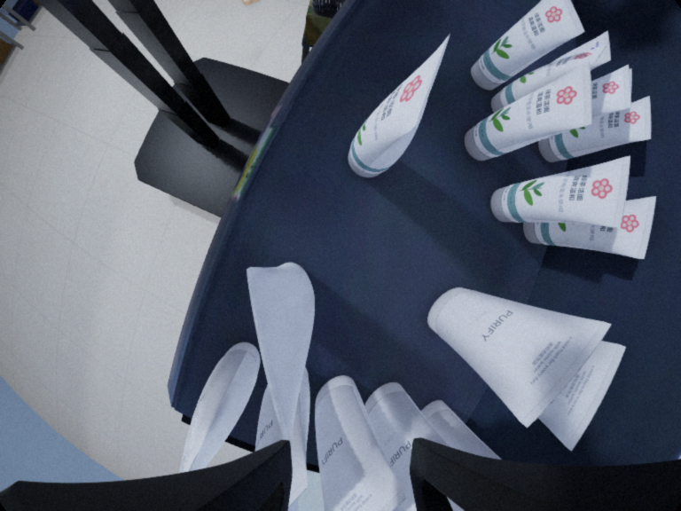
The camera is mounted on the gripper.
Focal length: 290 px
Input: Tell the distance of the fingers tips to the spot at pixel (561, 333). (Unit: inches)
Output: 5.7 in
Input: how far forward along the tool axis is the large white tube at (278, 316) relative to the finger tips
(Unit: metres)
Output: 0.039 m
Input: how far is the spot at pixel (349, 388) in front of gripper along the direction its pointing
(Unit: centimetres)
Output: 16.7 cm
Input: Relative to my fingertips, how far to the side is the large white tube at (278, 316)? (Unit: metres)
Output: 0.029 m left
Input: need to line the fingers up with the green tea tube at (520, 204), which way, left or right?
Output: Right
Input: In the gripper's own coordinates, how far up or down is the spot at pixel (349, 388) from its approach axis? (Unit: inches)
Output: 1.7 in down
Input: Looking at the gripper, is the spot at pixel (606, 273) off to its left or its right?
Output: Right
